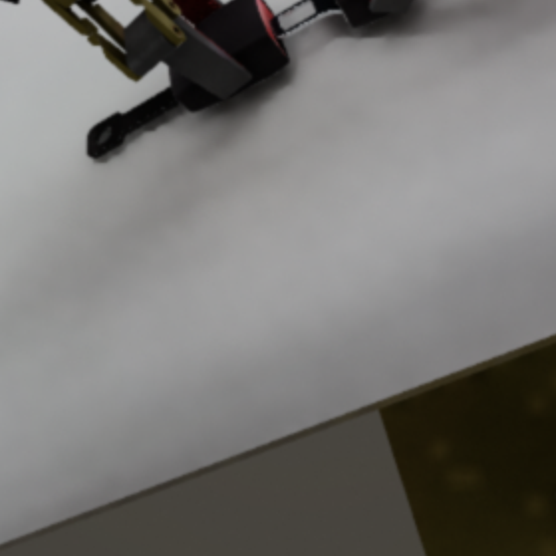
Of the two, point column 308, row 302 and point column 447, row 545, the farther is point column 447, row 545.
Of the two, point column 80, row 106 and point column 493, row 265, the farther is point column 80, row 106.
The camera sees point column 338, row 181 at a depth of 23.5 cm.
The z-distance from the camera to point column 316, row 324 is 22.1 cm.
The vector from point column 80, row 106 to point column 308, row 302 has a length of 25.7 cm.
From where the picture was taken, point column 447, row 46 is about 22.6 cm away.
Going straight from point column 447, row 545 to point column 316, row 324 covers 48.8 cm.
